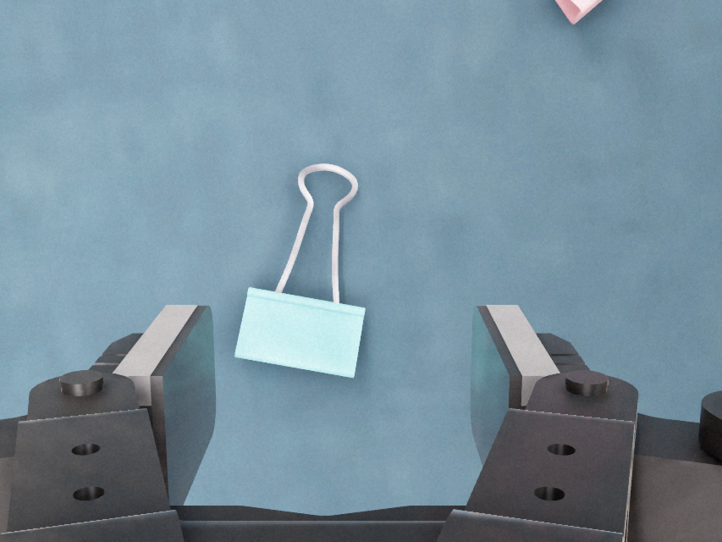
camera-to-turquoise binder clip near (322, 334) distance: 25.5 cm
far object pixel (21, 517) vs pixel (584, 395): pixel (584, 395)
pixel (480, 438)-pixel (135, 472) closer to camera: pixel (135, 472)
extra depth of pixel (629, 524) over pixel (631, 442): 2.4 cm
